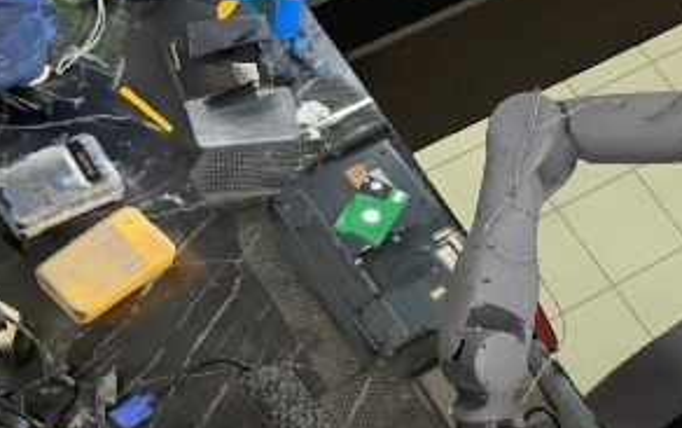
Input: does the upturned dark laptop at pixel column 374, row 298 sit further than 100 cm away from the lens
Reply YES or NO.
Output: YES
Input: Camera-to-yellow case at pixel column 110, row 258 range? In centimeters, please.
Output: That's 232 cm.
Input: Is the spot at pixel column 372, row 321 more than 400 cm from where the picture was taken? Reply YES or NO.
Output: NO
